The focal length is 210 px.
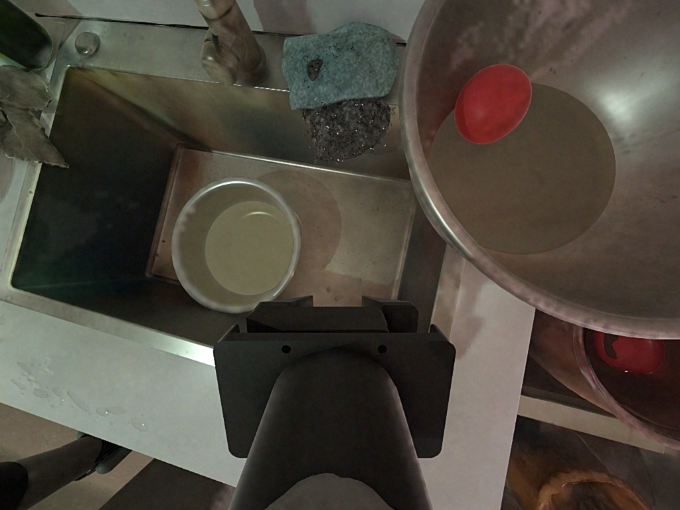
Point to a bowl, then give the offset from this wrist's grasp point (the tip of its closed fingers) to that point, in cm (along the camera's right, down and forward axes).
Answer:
(240, 242), offset (-21.0, -7.0, 25.4)

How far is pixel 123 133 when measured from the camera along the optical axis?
40.6 cm

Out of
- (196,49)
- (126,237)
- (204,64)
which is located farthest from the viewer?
(126,237)

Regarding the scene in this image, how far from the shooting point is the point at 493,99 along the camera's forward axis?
19.3 cm

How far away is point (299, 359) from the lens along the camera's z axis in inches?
3.43

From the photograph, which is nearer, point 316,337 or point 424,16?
point 316,337

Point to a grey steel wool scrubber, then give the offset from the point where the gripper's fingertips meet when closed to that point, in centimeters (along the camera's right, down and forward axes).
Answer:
(360,117), offset (2.7, -21.2, 6.4)

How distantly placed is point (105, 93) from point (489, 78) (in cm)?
59.6

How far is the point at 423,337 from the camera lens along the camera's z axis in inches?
3.47

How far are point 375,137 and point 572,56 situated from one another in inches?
8.18

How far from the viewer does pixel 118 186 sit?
1.365 ft

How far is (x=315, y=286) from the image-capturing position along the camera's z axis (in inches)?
18.16

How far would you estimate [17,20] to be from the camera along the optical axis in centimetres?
29.1

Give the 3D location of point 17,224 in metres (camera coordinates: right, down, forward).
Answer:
(-0.491, -0.047, 0.317)

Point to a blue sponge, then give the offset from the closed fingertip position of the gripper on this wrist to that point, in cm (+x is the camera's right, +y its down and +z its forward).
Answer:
[340,74], offset (0.4, -24.8, 4.3)

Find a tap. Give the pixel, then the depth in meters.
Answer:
[224, 70], 0.244 meters

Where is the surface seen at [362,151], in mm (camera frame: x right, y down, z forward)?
(30, -138, 277)

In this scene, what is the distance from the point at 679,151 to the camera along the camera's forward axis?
194 millimetres

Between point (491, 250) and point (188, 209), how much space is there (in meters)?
0.497

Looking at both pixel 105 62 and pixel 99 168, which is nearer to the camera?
pixel 105 62

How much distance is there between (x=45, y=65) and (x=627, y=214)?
80.6cm
